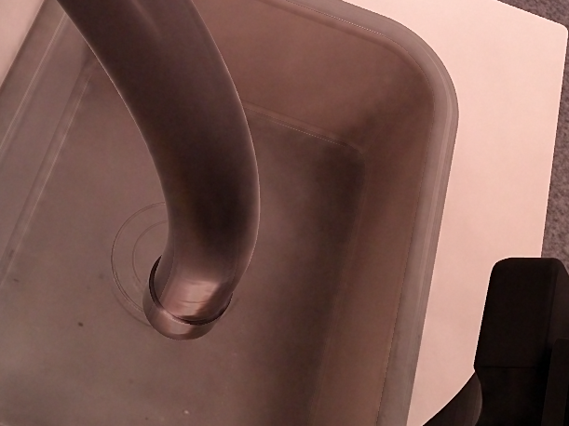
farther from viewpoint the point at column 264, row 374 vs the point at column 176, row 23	the point at column 264, row 374
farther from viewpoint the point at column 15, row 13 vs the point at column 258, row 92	the point at column 258, row 92
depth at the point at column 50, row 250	14.9 inches
